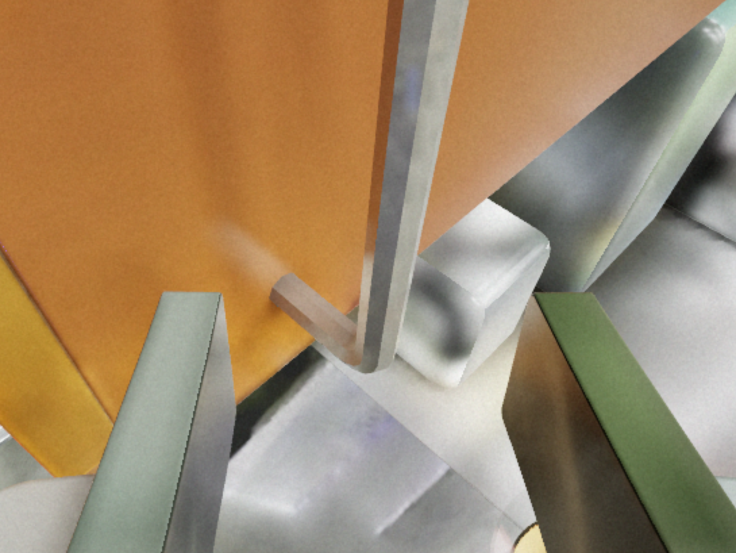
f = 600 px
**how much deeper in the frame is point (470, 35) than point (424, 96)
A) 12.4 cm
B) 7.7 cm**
B) 7.7 cm

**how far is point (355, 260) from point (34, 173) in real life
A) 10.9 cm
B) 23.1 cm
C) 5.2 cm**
A) 10.9 cm

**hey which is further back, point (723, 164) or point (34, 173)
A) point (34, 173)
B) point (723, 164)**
B) point (723, 164)

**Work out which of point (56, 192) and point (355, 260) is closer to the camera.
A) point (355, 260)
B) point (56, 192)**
B) point (56, 192)

